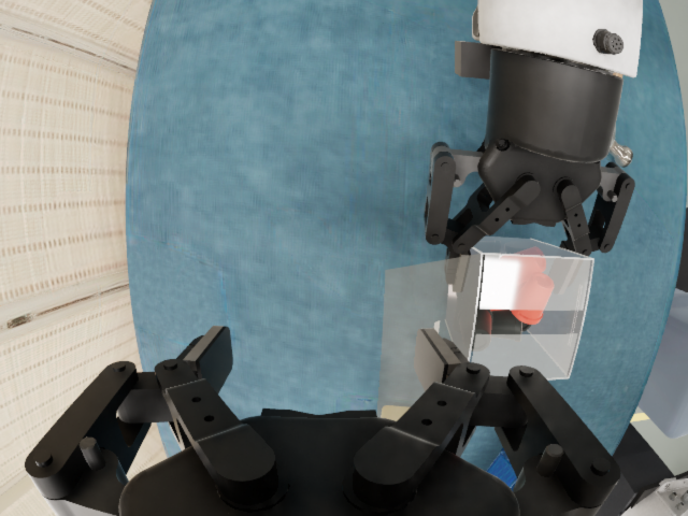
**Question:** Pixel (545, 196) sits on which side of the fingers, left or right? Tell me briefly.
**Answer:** From what I can see, right.

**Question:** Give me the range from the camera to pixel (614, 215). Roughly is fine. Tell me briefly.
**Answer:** About 16 cm from the camera.

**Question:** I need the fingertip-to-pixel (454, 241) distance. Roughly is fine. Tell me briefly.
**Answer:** Distance is 10 cm.

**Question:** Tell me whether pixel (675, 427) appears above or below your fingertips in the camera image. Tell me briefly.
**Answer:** In the camera image, pixel (675, 427) is below the fingertips.

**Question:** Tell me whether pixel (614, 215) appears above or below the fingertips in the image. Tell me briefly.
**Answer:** Pixel (614, 215) appears above the fingertips in the image.

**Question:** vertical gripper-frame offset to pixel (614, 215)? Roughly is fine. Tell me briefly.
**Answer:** 6 cm up in the tool frame.

